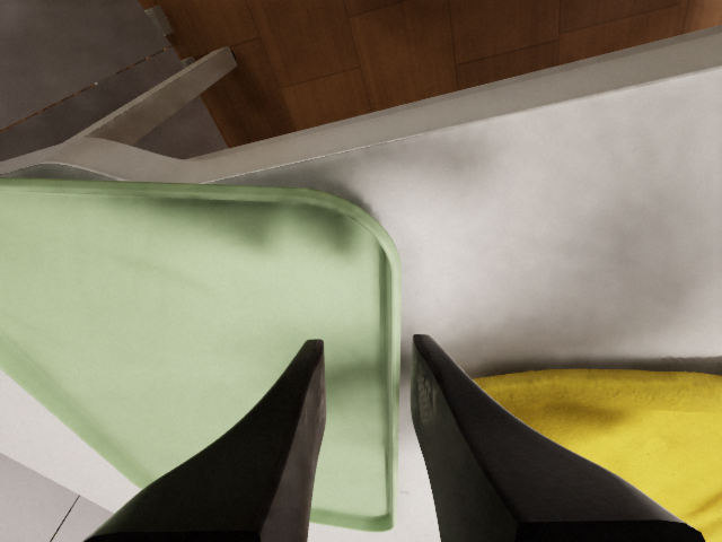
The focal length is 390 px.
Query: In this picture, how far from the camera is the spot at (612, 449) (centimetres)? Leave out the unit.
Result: 21.8
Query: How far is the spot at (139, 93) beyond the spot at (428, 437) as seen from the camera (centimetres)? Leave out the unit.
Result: 62.2
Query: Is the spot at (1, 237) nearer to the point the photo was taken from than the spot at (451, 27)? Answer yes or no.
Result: Yes.
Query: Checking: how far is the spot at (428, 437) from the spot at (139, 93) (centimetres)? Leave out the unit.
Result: 83.5
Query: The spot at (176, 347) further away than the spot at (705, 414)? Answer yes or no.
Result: Yes.
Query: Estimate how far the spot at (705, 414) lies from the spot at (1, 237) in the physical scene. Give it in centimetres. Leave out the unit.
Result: 34.5
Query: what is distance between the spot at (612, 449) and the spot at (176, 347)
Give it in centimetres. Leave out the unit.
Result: 25.3
